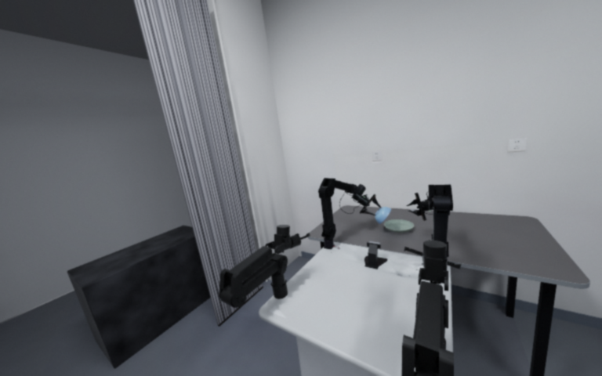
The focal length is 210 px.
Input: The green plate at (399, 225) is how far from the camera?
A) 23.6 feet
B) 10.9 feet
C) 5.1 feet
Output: C
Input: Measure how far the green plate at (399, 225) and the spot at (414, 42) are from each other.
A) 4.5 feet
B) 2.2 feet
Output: A
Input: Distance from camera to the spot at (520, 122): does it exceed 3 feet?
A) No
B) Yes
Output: B
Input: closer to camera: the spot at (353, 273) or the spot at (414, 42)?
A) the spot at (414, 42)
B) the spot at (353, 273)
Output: B
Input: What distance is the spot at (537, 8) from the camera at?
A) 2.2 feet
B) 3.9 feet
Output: B
